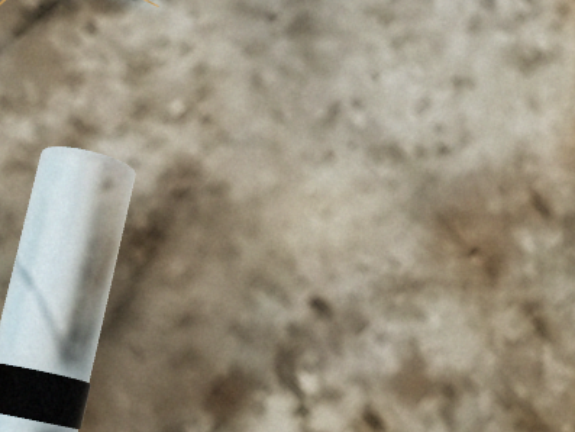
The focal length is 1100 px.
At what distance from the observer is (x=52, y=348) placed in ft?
0.646

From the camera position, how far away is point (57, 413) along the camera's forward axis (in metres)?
0.195

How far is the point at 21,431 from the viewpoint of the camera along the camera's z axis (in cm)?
19.3

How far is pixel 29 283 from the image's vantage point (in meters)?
0.200

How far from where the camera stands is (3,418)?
194 millimetres

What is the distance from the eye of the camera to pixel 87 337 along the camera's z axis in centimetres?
20.2

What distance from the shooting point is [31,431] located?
0.193m

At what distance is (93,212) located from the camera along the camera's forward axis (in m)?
0.204

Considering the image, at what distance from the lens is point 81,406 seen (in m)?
0.201
